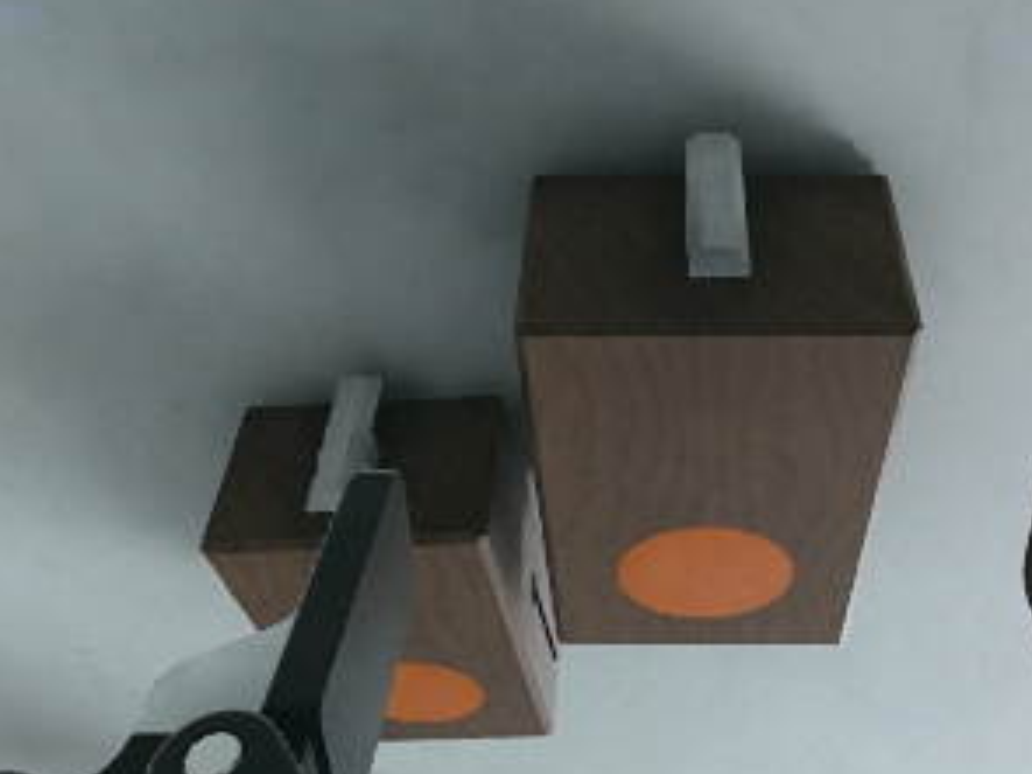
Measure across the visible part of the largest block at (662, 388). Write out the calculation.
True span: about 5.5 cm
Edge pixels: (522, 388), (908, 388)
Span in pixels = 908 - 522 = 386 px
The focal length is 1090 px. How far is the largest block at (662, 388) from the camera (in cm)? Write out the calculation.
Depth = focal length * true span / span in pixels = 1090 * 5.5 / 386 = 15.5 cm
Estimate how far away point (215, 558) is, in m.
0.19
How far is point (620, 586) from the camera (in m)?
0.19
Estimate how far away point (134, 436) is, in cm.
22.1
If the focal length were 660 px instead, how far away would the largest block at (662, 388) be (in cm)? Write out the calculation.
Depth = focal length * true span / span in pixels = 660 * 5.5 / 386 = 9.4 cm
